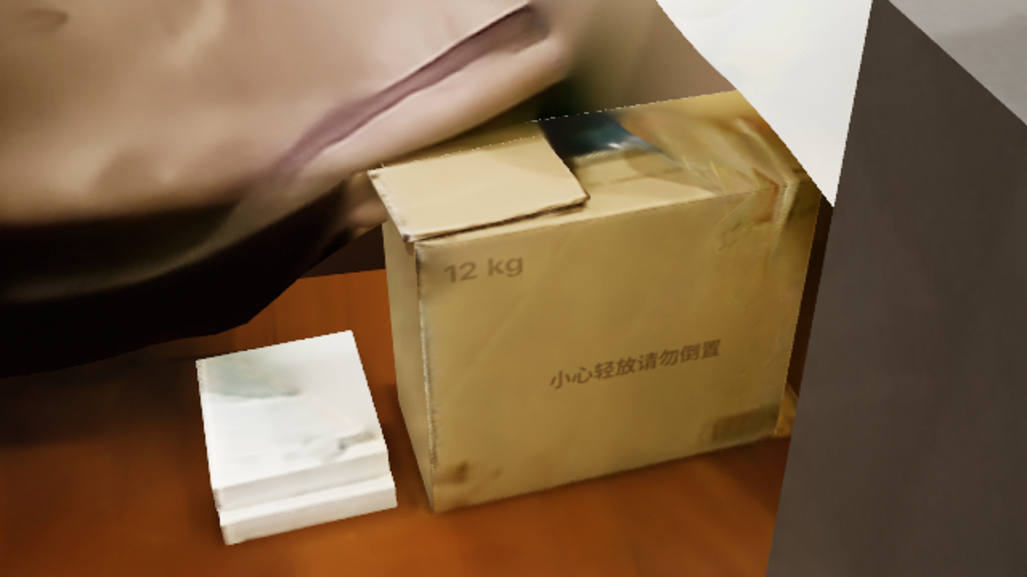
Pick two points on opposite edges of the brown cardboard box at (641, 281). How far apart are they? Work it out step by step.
Real size ≈ 29.1 cm
Endpoints: (393, 337), (811, 243)
Size in pixels = √((811 - 393)² + (337 - 243)²) = 428 px
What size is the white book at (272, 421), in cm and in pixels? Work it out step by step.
Real size ≈ 12.2 cm
Endpoints: (205, 437), (372, 399)
Size in pixels = √((372 - 205)² + (437 - 399)²) = 171 px
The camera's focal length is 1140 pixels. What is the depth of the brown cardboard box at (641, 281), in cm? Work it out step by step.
Distance = focal length × real size / size in pixels = 1140 × 29.1 / 428 = 77.5 cm
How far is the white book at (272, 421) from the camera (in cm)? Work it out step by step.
Distance = focal length × real size / size in pixels = 1140 × 12.2 / 171 = 81.3 cm
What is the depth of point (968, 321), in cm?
31.7
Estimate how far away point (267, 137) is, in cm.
75.5
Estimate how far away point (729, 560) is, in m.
0.780
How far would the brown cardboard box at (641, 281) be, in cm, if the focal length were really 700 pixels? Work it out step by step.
Distance = focal length × real size / size in pixels = 700 × 29.1 / 428 = 47.6 cm
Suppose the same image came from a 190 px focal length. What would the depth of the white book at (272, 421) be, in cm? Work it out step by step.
Distance = focal length × real size / size in pixels = 190 × 12.2 / 171 = 13.6 cm
